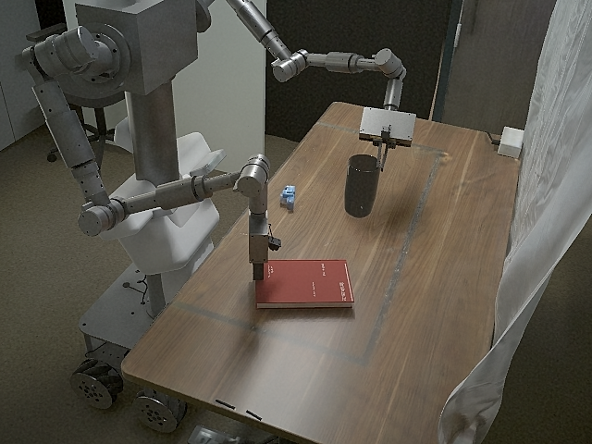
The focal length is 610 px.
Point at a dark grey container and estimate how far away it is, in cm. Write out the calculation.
Position in the image: (361, 180)
Edge pixels: (358, 218), (365, 154)
Span in pixels = √((365 − 358)² + (218 − 154)²) = 64 px
Physical span ≈ 18.5 cm
Distance from the camera = focal length × physical span ÷ span in pixels = 610 × 18.5 ÷ 64 = 176.3 cm
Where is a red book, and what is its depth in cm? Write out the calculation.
Position in the image: (330, 283)
Edge pixels: (255, 285), (350, 283)
Span in pixels = √((350 − 255)² + (285 − 283)²) = 95 px
Physical span ≈ 23.5 cm
Distance from the camera = focal length × physical span ÷ span in pixels = 610 × 23.5 ÷ 95 = 150.9 cm
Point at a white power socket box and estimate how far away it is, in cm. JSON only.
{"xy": [511, 150], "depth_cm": 210.9}
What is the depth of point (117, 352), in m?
2.266
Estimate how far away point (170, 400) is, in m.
2.092
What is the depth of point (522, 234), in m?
1.395
